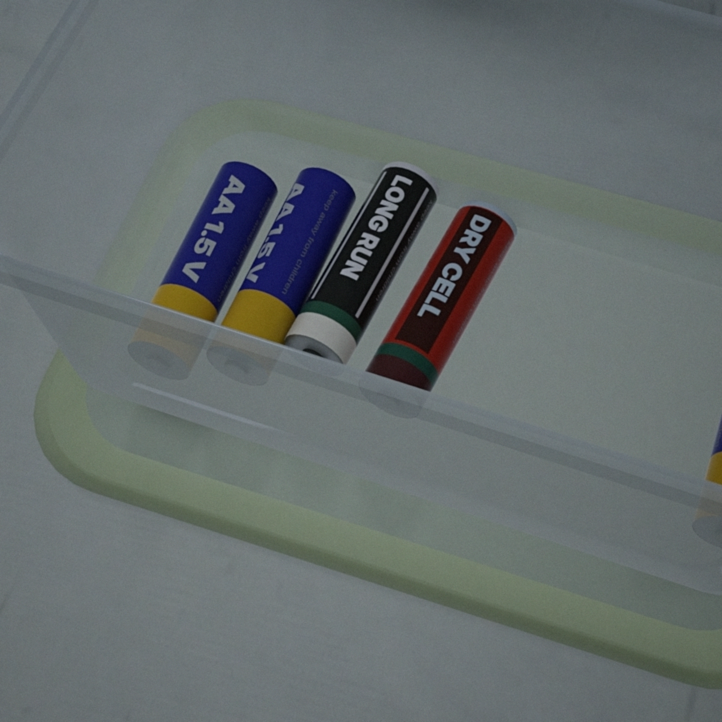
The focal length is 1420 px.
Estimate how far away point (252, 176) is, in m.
0.308
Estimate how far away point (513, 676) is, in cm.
27.3
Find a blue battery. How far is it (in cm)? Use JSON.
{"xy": [201, 268], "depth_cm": 29.6}
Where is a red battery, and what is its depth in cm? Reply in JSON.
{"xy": [407, 357], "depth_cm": 28.6}
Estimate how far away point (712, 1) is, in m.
0.358
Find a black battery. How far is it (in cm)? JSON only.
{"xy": [359, 266], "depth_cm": 29.7}
